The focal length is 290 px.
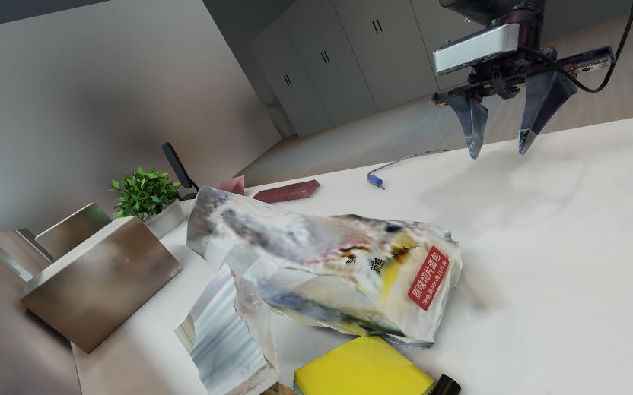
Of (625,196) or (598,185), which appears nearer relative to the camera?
(625,196)

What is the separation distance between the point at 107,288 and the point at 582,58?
0.888 m

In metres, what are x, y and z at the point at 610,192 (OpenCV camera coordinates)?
(0.330, -0.004, 0.337)

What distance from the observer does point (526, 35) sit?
0.325 meters

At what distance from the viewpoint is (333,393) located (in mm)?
213

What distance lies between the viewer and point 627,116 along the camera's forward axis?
160.5 cm

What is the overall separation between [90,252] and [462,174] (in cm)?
78.7

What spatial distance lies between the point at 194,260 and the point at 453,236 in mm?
658

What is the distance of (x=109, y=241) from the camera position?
645mm

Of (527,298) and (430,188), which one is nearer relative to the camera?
(527,298)

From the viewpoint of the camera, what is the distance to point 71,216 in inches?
44.65

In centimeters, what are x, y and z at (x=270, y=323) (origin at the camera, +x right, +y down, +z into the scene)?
(-3.8, 10.2, 22.5)

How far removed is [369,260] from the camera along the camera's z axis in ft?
0.919

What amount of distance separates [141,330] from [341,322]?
1.706 ft

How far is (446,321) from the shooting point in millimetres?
296

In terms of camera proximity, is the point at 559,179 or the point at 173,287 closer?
the point at 559,179

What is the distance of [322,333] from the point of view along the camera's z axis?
35.7 centimetres
